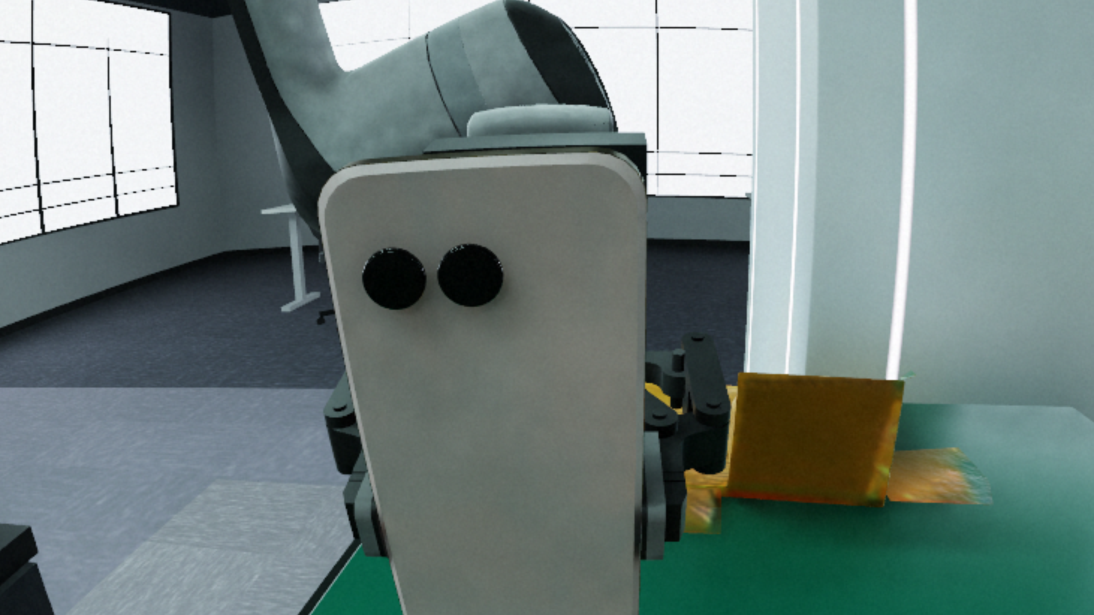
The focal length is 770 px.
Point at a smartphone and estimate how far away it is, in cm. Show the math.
Pixel: (505, 506)
Opposite edges: (353, 404), (645, 404)
Size in the image = 645 − 353 = 292 px
True size ≈ 7.4 cm
Distance = focal length × true size / size in the image = 770 × 7.4 / 292 = 19.5 cm
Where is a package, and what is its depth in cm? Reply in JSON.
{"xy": [822, 461], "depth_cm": 60.7}
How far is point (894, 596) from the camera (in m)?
0.489
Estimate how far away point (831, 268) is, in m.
0.856
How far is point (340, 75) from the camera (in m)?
0.376
